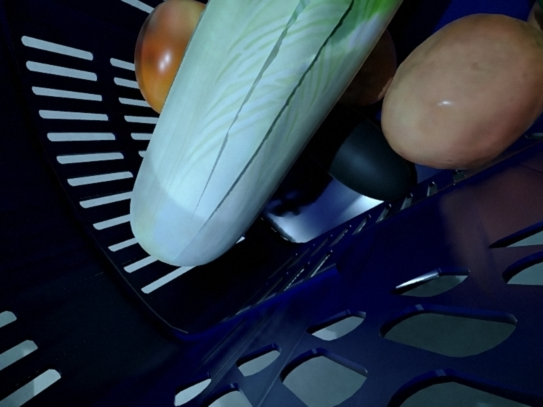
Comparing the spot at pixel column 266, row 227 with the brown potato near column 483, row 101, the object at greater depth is the spot at pixel column 266, row 227.
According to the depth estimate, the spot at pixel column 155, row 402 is 14.5 cm from the camera.
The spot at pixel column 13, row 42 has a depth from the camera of 24.1 cm.
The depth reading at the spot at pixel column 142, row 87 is 29.3 cm.
